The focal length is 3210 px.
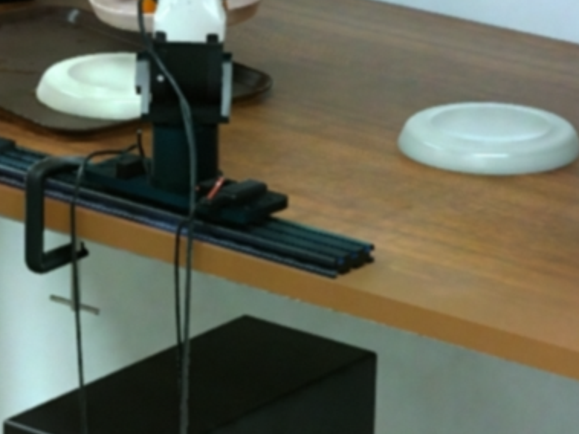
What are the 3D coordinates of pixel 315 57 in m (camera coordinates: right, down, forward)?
(0.029, -0.176, 3.530)

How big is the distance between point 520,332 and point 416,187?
1.300 feet

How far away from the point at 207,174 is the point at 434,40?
2.332ft

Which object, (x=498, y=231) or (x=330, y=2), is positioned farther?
(x=330, y=2)

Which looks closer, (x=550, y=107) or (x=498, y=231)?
(x=498, y=231)

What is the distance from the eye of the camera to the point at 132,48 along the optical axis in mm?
3537

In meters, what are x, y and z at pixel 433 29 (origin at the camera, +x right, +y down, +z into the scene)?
(0.163, -0.212, 3.648)

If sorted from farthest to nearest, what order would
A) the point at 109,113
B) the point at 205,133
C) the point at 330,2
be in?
1. the point at 330,2
2. the point at 109,113
3. the point at 205,133

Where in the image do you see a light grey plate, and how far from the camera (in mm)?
(494, 145), 3161 mm

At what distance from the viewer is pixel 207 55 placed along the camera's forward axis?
9.627 feet

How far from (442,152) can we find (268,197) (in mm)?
280

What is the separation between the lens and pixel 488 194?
3.088 m

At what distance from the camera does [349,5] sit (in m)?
3.741

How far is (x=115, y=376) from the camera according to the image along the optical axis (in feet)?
11.425

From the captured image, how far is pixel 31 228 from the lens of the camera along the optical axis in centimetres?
303.5

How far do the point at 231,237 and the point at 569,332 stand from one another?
0.349 metres

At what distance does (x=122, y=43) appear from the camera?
3554 mm

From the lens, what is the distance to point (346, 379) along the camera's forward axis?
139.01 inches
